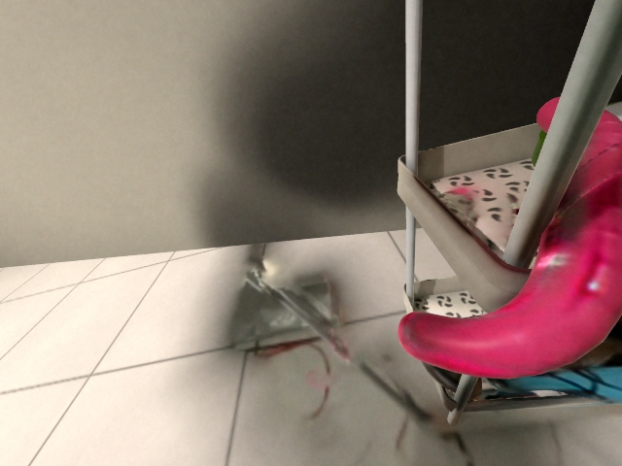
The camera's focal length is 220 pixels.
Report the depth value at the white basket rack at pixel (596, 62).
69 millimetres

Which is the far one, point (388, 63) or point (415, 212)?
point (388, 63)

From the camera's point of view, is point (439, 5) or point (546, 358) farther away?
point (439, 5)

Depth estimate for point (590, 227), please.
89 millimetres

Please tell me the depth of point (429, 33) as seen from the camera.
384 millimetres

